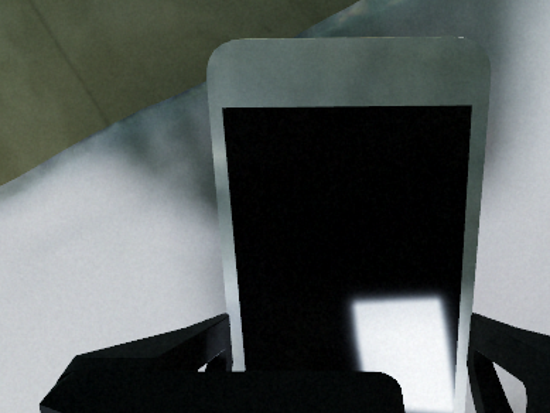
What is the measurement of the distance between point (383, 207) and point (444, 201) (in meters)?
0.02

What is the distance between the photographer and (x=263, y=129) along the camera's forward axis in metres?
0.18

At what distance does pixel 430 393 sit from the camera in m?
0.20

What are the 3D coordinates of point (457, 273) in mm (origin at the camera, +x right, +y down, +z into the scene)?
(56, 20, 190)

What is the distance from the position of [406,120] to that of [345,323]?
6.7cm

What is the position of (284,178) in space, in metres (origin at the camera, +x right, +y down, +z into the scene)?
(0.003, -0.008, 0.186)

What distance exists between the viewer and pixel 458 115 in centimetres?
17.4

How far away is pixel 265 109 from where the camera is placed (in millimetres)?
180

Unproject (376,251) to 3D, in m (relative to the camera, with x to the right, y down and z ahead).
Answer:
(0.031, 0.013, 0.190)

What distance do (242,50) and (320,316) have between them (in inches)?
3.29

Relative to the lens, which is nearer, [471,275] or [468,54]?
[468,54]

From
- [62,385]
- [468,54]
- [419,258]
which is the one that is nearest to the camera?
[62,385]

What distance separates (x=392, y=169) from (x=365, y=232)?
0.02 m

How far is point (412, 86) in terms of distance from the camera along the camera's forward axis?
17.3 centimetres

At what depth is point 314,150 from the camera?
0.18 m

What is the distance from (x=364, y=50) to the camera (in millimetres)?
172

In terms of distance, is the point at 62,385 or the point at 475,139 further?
the point at 475,139

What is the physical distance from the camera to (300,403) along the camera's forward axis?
0.12m

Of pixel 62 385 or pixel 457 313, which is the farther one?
pixel 457 313

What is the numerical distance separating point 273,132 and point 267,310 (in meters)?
0.06

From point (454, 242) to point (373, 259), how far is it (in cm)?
2.5

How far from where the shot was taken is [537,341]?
0.14m

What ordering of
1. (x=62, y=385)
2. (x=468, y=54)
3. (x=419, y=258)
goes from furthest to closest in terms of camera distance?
1. (x=419, y=258)
2. (x=468, y=54)
3. (x=62, y=385)
